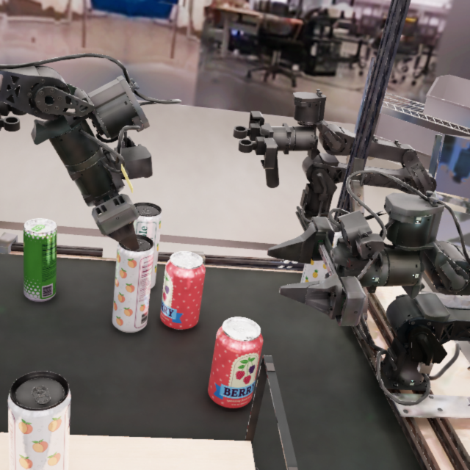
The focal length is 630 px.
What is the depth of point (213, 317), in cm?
109.9
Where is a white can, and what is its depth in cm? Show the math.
Pixel: (131, 272)
Edges: (114, 282), (150, 284)
Apparent size = √((150 - 114)² + (284 - 282)²) = 36 px
Physical size ≈ 5.7 cm
Distance = focal length · physical size / apparent size = 630 · 5.7 / 36 = 99.8 cm
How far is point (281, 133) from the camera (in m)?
1.41
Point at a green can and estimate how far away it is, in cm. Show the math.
Pixel: (43, 241)
Edges: (40, 218), (40, 301)
Apparent size = 301 - 218 = 83 px
Physical size ≈ 14.2 cm
Distance = focal length · physical size / apparent size = 630 · 14.2 / 83 = 107.8 cm
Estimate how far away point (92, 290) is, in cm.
112.1
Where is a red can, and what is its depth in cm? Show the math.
Pixel: (225, 383)
Edges: (226, 407), (244, 317)
Apparent size = √((244 - 226)² + (407 - 317)²) = 92 px
Physical size ≈ 13.0 cm
Distance = focal length · physical size / apparent size = 630 · 13.0 / 92 = 89.0 cm
